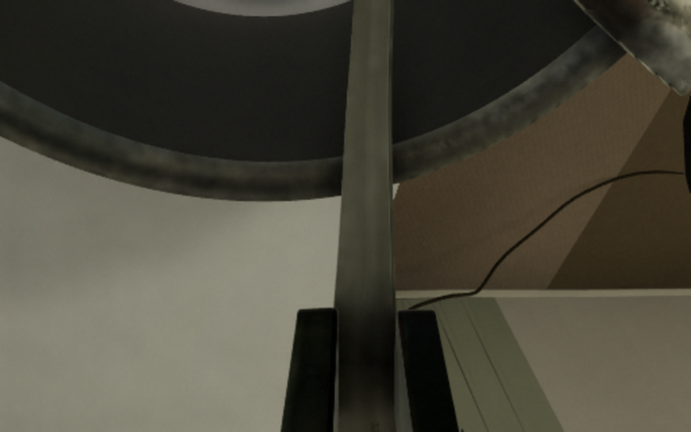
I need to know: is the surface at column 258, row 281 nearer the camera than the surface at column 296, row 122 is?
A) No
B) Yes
A)

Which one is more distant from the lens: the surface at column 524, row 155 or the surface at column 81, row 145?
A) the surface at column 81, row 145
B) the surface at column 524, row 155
B)

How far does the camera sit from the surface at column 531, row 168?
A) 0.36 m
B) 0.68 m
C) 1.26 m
C)

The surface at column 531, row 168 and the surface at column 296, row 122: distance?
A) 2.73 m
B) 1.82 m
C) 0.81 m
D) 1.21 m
D)

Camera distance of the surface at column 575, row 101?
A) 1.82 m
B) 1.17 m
B)

